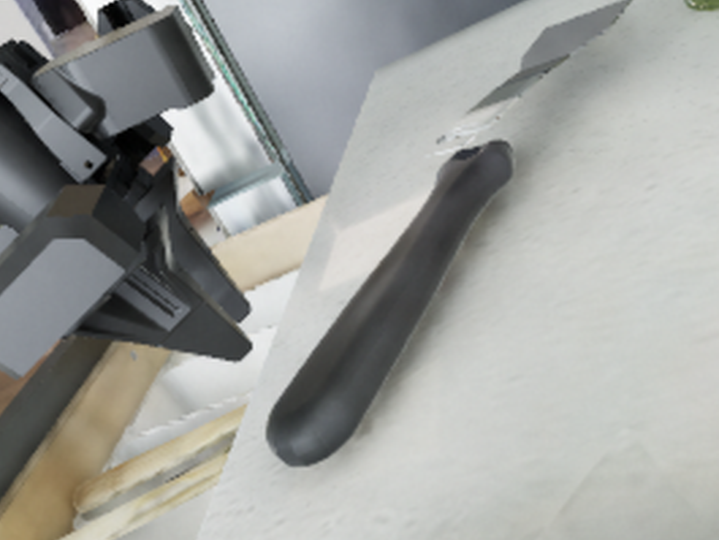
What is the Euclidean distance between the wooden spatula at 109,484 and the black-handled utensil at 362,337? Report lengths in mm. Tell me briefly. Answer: Around 358 mm.
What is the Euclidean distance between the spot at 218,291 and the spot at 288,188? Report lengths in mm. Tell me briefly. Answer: Around 425 mm.
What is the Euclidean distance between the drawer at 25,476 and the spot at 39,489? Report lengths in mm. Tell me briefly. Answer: Around 11 mm.
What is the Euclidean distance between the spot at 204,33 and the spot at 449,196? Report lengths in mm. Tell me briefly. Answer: Around 502 mm.
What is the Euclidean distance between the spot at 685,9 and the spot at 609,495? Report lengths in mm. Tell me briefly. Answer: Around 371 mm.
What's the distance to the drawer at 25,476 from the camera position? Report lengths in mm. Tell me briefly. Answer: The drawer at 25,476 sits about 541 mm away.
